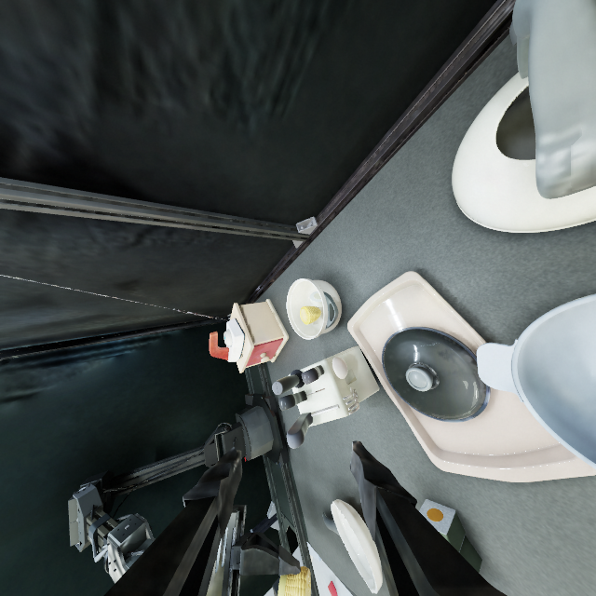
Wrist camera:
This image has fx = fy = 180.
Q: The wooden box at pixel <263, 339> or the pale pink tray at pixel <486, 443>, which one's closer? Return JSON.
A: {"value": "pale pink tray"}
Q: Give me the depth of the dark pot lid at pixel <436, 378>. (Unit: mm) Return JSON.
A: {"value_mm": 214}
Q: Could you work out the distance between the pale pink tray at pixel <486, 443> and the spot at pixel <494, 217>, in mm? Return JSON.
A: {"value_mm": 232}
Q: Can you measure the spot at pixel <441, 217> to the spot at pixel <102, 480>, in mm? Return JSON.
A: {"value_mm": 866}
